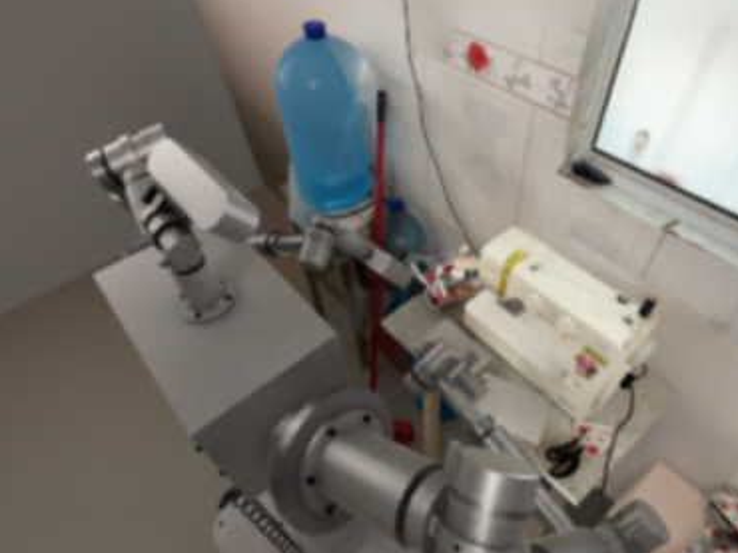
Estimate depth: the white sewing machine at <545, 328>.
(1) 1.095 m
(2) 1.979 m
1
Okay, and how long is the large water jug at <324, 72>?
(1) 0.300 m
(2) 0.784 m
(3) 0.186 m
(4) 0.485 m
4
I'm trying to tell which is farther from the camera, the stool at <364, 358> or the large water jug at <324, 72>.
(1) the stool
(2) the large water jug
1
